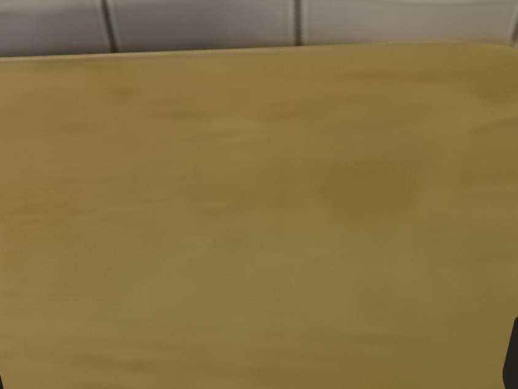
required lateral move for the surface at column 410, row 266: Right
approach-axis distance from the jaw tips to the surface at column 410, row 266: 14.2cm
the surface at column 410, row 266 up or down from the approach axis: Down
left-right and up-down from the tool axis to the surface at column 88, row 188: 6.9cm to the left; 7.6cm down
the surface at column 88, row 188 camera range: 31.4cm
